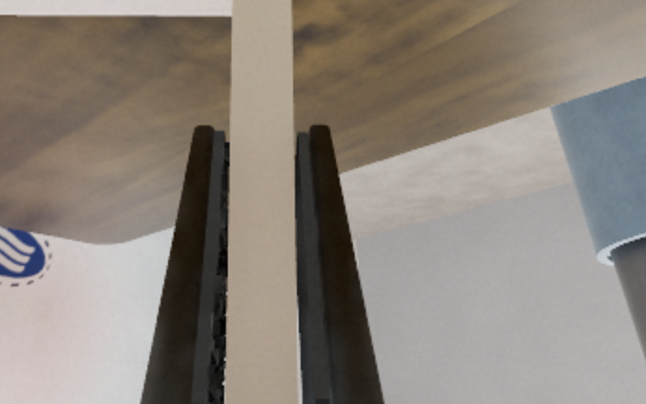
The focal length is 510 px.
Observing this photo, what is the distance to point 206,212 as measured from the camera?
89mm

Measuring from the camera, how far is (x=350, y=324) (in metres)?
0.081

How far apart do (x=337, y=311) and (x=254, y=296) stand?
0.078 feet

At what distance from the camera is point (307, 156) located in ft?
0.324

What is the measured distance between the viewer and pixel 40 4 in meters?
0.166

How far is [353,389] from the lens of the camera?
0.250 ft

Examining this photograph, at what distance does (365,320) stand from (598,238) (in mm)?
402

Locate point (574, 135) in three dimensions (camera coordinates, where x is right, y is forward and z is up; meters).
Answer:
(0.198, 0.442, 0.059)

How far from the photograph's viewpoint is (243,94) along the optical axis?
10.3 cm

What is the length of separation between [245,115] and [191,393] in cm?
5.2

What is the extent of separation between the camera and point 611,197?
1.340 ft

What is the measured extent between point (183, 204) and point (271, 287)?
24 millimetres

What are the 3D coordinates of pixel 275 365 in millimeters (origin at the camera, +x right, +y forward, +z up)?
(-10, 100, -28)

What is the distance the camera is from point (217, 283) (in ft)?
0.280

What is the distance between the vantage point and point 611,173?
1.334ft

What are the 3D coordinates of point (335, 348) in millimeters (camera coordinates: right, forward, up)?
(1, 79, -20)
